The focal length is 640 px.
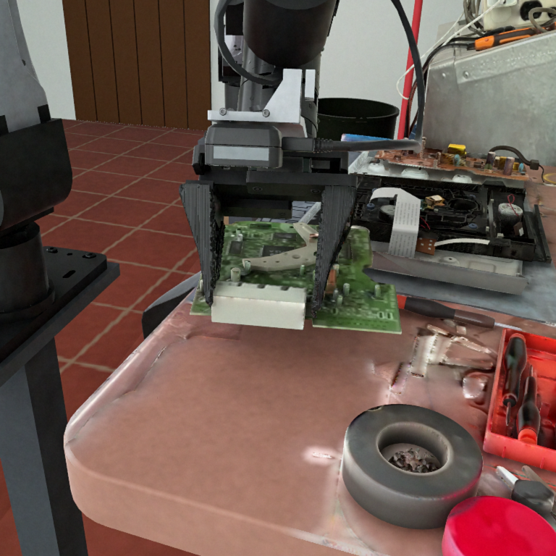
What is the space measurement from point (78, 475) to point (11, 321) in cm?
14.7

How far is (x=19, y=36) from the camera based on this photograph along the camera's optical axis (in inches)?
15.96

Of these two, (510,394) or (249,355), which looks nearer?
(510,394)

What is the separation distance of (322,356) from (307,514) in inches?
5.97

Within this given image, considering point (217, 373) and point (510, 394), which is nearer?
point (510, 394)

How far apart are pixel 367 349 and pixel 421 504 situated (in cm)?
17.3

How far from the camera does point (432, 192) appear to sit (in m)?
0.71

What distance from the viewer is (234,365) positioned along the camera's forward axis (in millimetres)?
466

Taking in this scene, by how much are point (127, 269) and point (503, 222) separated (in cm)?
167.4

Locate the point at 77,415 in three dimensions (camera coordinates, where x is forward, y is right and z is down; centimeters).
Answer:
(41.2, -13.0, 8.9)

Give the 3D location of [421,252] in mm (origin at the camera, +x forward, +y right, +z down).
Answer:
(626, 141, -25)

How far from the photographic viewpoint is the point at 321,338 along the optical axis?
1.647 ft

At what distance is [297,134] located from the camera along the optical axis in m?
0.40

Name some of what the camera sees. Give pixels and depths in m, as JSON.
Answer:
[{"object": "white ribbon cable", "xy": [402, 227], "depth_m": 0.628}, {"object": "black tape roll", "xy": [363, 468], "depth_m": 0.344}, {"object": "screwdriver", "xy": [517, 345], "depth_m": 0.468}]

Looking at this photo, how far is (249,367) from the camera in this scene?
1.524 feet

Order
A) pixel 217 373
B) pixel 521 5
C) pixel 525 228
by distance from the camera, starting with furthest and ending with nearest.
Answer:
1. pixel 521 5
2. pixel 525 228
3. pixel 217 373

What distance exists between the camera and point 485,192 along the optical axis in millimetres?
718

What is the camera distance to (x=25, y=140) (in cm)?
41.3
